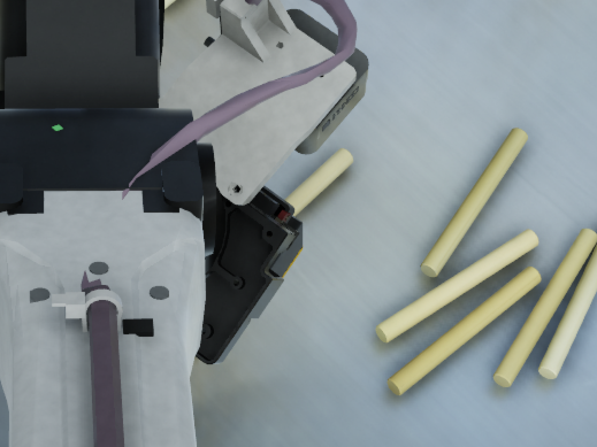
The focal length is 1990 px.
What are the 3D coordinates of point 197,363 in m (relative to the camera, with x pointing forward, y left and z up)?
(0.886, 0.045, -0.062)

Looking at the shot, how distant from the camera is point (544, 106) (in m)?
0.974

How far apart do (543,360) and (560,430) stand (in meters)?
0.032

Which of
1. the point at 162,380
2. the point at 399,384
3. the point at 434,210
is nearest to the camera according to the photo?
the point at 162,380

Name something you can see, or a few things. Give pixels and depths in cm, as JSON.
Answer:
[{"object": "wooden dowel", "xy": [297, 194], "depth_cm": 92.3}]

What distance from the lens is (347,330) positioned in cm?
90.2

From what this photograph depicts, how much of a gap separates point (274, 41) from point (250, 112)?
3.1 centimetres

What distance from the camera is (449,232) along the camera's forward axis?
922 millimetres

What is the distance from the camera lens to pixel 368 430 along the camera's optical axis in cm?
87.8

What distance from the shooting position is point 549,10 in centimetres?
100.3

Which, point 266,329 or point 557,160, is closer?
point 266,329

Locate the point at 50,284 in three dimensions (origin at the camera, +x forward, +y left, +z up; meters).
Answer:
(0.539, 0.067, -0.017)

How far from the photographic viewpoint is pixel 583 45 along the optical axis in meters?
0.995

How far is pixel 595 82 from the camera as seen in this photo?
98.4cm

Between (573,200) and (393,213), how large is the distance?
0.087 m

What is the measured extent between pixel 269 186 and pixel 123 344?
0.422 m

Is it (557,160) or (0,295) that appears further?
(557,160)

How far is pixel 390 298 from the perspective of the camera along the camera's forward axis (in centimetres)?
91.2
